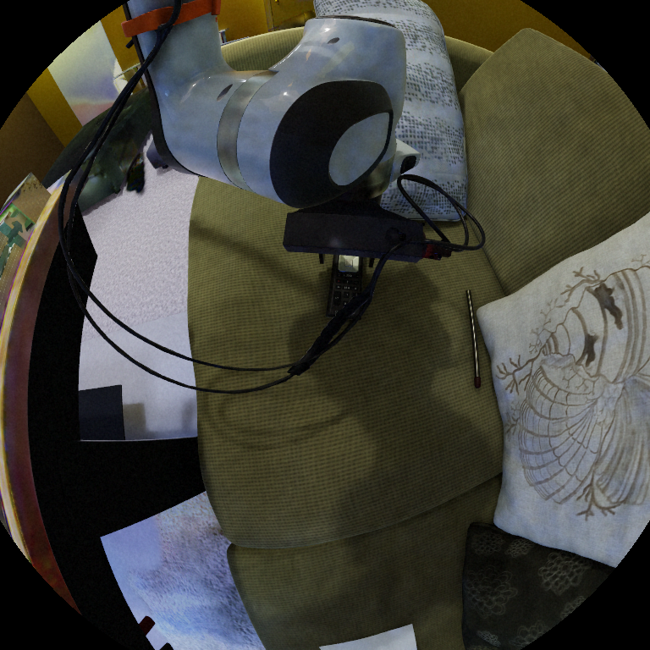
I'd like to know the distance between the pen at <470, 309> and the spot at <503, 449>. -> Just about 24.7 cm.
farther from camera: the pen at <470, 309> than the spot at <567, 489>? -> Yes
Quick check: how far is the spot at <354, 275> from the spot at <76, 459>? -> Close to 44.2 cm.
What's the additional depth of the spot at <355, 480> compared with the spot at <399, 184>? -> It's 8.3 cm deeper.
How far back from the lens is the spot at <76, 459>? -> I'd estimate 13.9 cm.
What distance separates the spot at <355, 480> from the spot at <399, 184>? -> It comes to 36.2 cm.
